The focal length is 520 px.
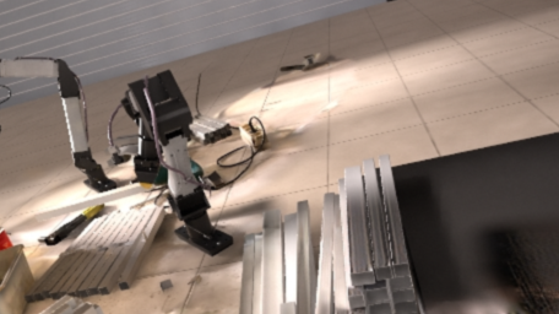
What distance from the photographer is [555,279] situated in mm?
701

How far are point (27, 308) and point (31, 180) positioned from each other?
1.199m

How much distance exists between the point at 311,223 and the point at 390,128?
58.1 cm

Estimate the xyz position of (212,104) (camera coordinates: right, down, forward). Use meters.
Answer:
(-0.345, -0.264, 2.662)

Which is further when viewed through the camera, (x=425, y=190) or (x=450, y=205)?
(x=425, y=190)

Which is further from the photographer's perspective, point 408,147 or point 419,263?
point 408,147

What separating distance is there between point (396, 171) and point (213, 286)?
47.0 cm

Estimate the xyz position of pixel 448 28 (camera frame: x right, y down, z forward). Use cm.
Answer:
(87.8, -66.4, 277.8)

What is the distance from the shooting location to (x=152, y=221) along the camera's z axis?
143.8cm

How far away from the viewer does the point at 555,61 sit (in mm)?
1831

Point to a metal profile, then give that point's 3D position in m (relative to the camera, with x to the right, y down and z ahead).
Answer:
[325,280], at (0.072, 0.196, 0.809)

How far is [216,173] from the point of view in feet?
5.540

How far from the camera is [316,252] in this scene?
110.7cm

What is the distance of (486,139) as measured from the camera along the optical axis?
1407 millimetres

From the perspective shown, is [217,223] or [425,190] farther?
[217,223]

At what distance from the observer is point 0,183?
2379mm

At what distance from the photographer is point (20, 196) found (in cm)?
209.1

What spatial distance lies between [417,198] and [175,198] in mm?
557
